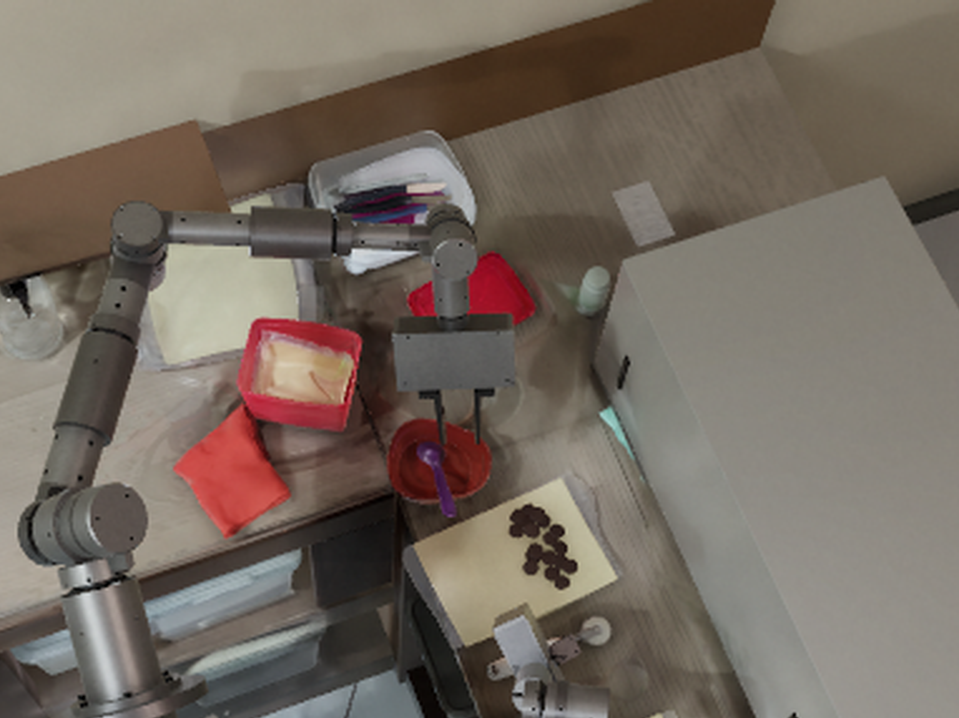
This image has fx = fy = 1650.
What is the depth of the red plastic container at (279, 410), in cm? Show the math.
Real span: about 14.7 cm
Edges: (287, 423), (307, 321)
Span in the image = sqrt((307 - 287)^2 + (423 - 321)^2) = 104 px
Distance = focal length * real span / span in the image = 1650 * 14.7 / 104 = 233.2 cm
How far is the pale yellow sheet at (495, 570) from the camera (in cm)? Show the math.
Real span: about 26.2 cm
Edges: (425, 602), (597, 525)
Span in the image = sqrt((597 - 425)^2 + (602 - 525)^2) = 188 px
Distance = focal length * real span / span in the image = 1650 * 26.2 / 188 = 229.9 cm
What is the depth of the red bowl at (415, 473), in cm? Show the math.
Real span: about 11.3 cm
Edges: (412, 419), (412, 501)
Span in the image = 501 - 419 = 82 px
Distance = focal length * real span / span in the image = 1650 * 11.3 / 82 = 227.4 cm
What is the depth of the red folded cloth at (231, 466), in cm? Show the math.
Real span: about 13.2 cm
Edges: (208, 435), (265, 511)
Span in the image = sqrt((265 - 208)^2 + (511 - 435)^2) = 95 px
Distance = focal length * real span / span in the image = 1650 * 13.2 / 95 = 229.3 cm
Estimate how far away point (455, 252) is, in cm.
188.6
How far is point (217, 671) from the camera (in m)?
2.727
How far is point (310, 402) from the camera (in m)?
2.217
